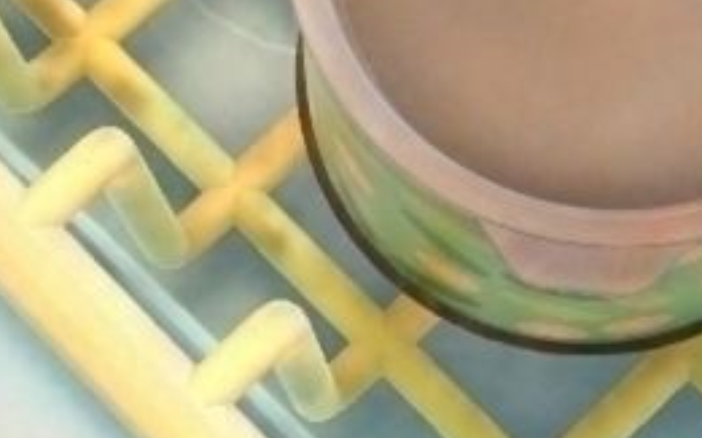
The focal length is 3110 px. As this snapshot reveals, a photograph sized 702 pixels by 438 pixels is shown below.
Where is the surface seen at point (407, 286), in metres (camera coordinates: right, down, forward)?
(0.006, 0.008, 0.350)

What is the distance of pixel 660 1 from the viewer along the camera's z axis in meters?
0.308

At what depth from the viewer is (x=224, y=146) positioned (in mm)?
367

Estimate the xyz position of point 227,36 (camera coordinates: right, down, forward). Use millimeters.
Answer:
(-15, -22, 370)

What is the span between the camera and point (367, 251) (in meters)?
0.351

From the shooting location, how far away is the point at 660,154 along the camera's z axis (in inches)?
12.01

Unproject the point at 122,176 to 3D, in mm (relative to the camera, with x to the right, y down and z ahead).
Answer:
(-22, -4, 307)

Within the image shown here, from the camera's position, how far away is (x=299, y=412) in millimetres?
344

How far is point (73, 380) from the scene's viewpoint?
1.006 ft

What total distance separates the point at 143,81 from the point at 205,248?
0.021m

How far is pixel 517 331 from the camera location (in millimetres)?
347

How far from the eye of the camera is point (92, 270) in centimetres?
30.2

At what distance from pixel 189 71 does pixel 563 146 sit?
0.076m

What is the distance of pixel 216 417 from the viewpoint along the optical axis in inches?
11.73
